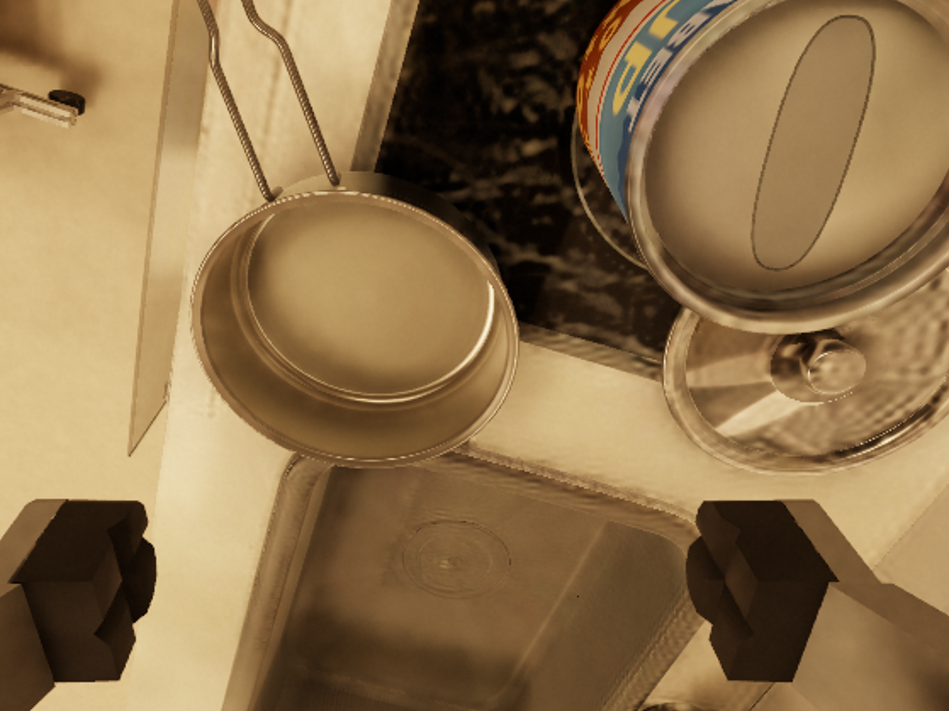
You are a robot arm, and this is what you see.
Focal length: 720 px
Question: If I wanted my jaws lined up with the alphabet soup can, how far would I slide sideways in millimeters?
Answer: 79 mm right

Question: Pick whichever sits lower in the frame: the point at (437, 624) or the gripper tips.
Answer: the point at (437, 624)

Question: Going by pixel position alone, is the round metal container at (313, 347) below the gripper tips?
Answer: no

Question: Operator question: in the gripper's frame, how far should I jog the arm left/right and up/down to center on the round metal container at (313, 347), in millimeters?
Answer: 34 mm left and 41 mm down

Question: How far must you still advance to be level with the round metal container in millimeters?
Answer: 135 mm

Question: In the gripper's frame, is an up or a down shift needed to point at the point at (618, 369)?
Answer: down

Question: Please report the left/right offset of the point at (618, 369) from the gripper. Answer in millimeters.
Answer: 68 mm right

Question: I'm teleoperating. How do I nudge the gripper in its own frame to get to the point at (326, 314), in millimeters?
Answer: 29 mm left, 28 mm down and 133 mm forward

